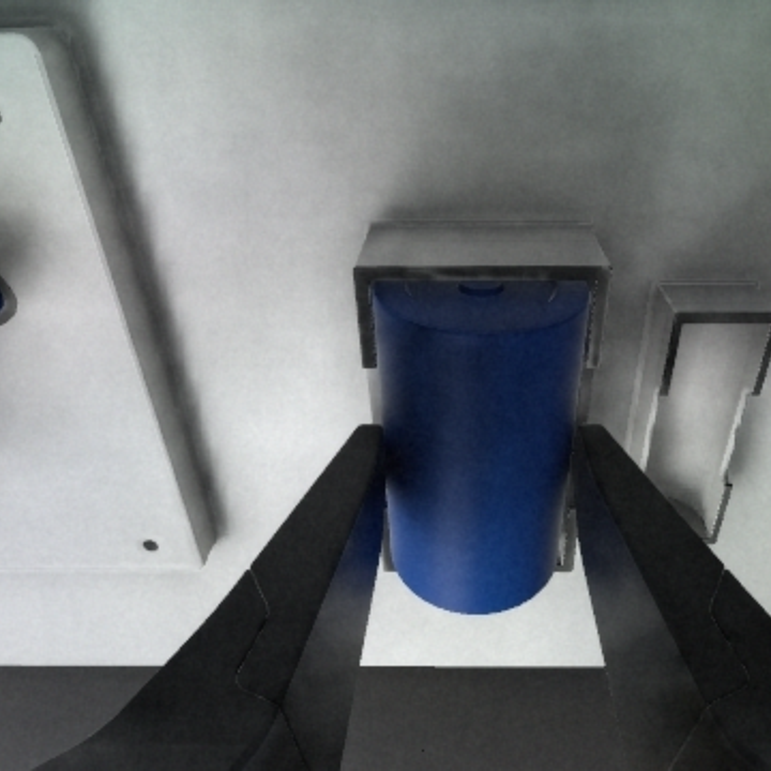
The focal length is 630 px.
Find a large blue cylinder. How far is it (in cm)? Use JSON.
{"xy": [491, 390], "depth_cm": 8.8}
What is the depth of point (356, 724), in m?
0.208
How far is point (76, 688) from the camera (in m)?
0.198
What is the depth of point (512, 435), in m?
0.092
